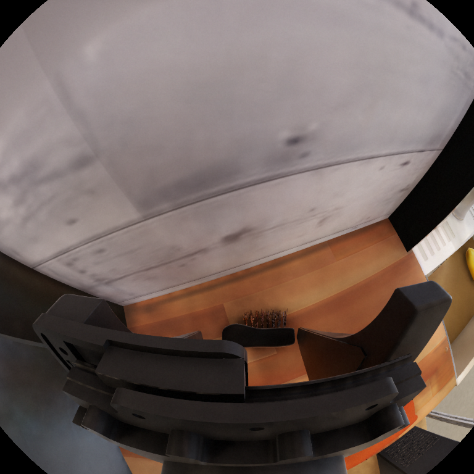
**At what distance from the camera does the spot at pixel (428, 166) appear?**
13 centimetres

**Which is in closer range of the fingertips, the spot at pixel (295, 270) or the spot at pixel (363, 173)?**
The spot at pixel (295, 270)

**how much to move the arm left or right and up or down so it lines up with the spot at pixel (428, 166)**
17 centimetres to the right, then 14 centimetres up

